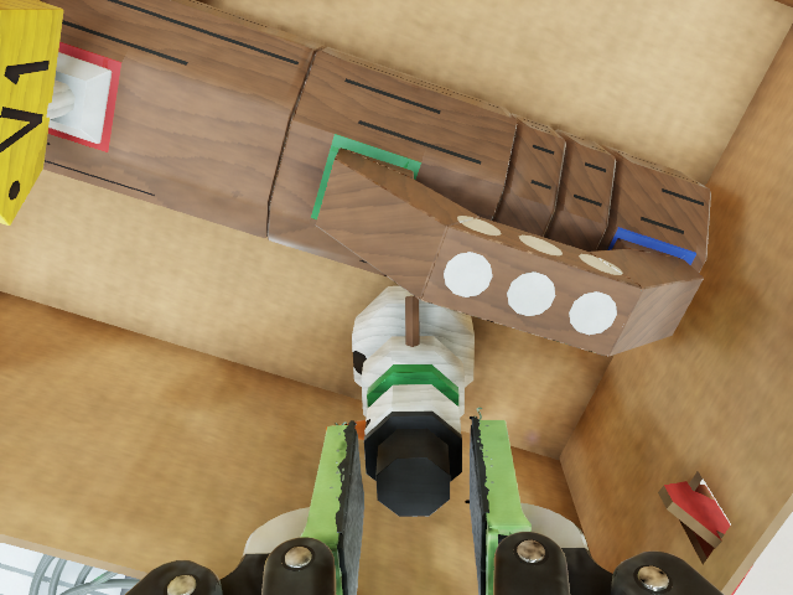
lateral correction for pixel (34, 176): left
fingertip plane to pixel (389, 119): 3 cm
pixel (435, 138) forward distance from tips along the approach axis: 3 cm
